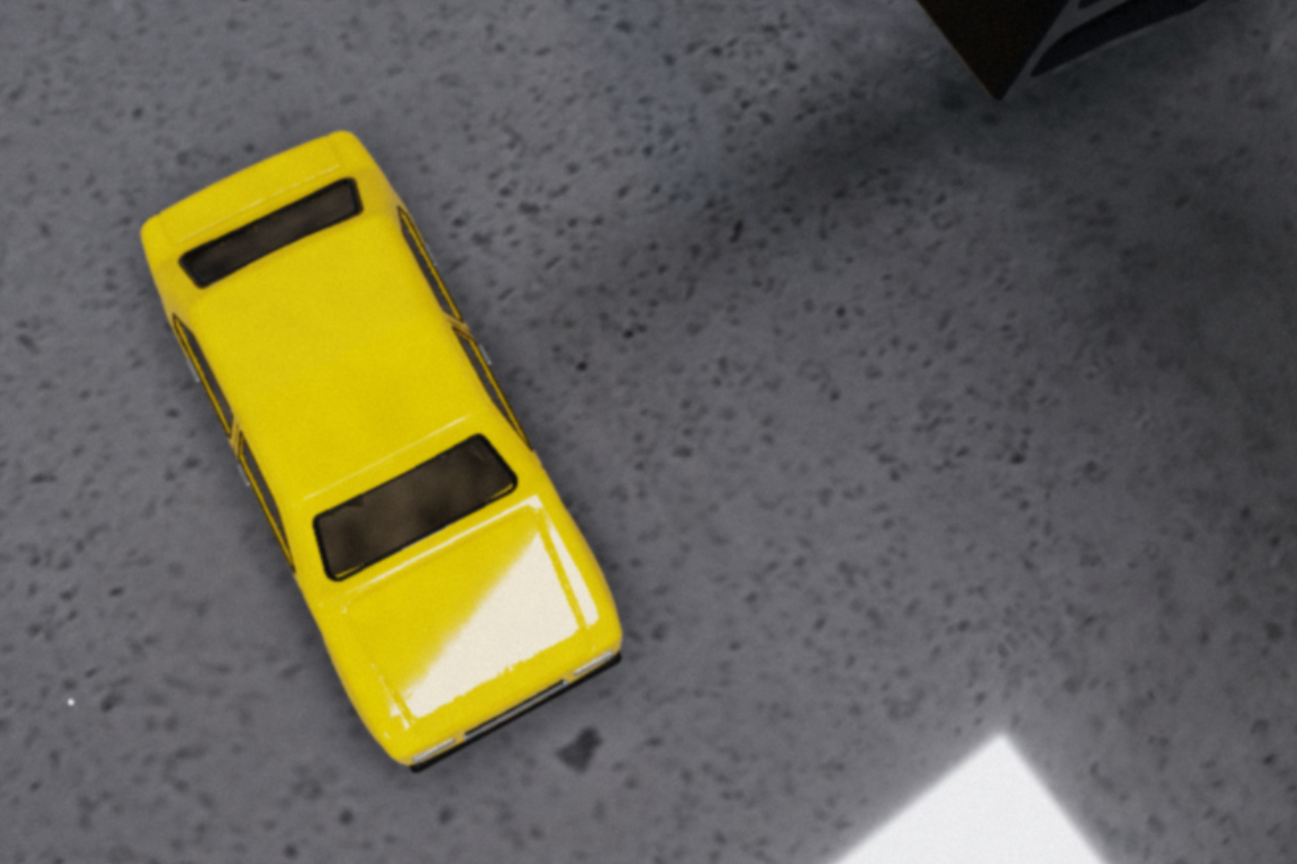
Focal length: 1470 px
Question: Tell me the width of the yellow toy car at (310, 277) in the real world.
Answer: Somewhere near 4.3 cm.

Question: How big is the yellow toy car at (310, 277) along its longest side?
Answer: I'd guess 10.4 cm.

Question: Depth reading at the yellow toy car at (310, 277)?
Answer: 23.3 cm, roughly.

